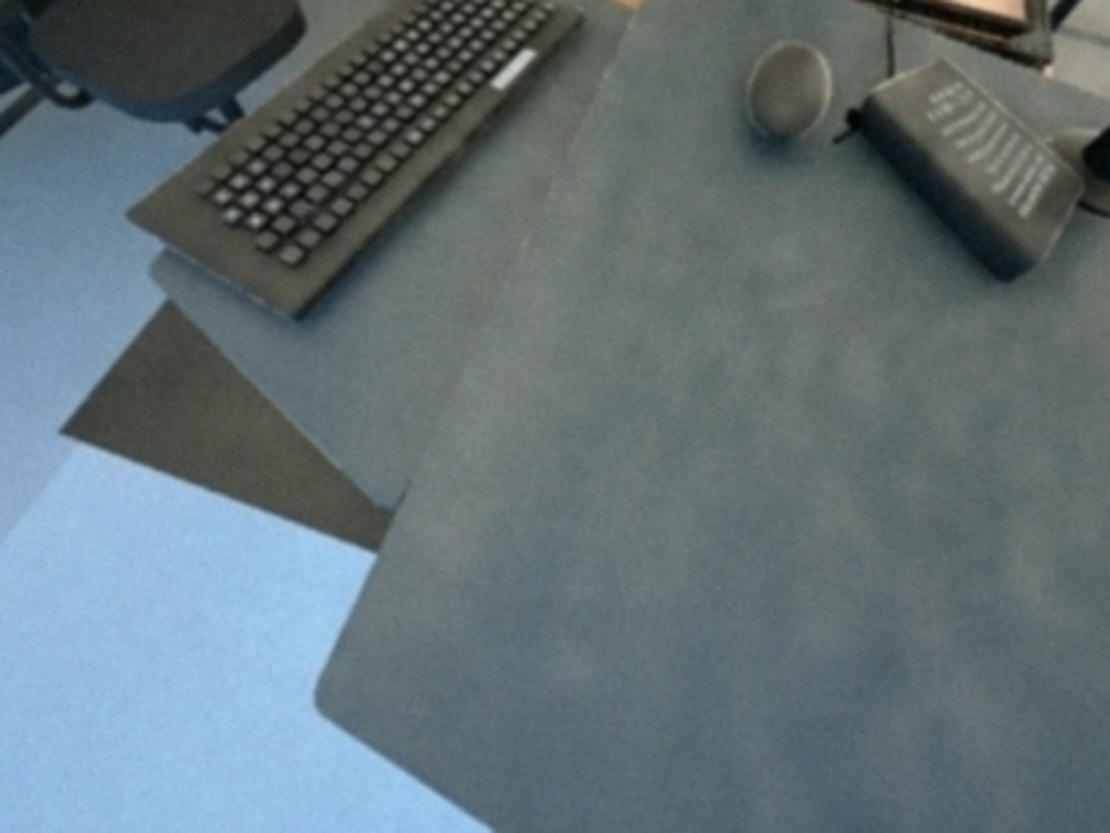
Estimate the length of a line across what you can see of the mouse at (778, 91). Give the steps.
True span ≈ 6.3 cm
Opposite edges: (748, 91), (829, 91)
Span in the image = 829 − 748 = 81 px
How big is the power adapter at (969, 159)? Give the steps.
True span ≈ 17.0 cm
Opposite edges: (891, 81), (1052, 241)
Span in the image = √((1052 − 891)² + (241 − 81)²) = 227 px
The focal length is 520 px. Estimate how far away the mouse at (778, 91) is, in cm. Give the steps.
Distance = focal length × true span ÷ span in the image = 520 × 6.3 ÷ 81 = 40.4 cm
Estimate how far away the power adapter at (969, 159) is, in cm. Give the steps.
Distance = focal length × true span ÷ span in the image = 520 × 17.0 ÷ 227 = 38.9 cm
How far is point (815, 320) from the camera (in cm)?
35.8
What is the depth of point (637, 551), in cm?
28.8
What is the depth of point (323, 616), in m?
1.14
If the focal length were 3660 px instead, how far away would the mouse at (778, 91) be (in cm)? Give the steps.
Distance = focal length × true span ÷ span in the image = 3660 × 6.3 ÷ 81 = 284.7 cm
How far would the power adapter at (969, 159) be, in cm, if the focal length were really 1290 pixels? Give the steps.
Distance = focal length × true span ÷ span in the image = 1290 × 17.0 ÷ 227 = 96.6 cm
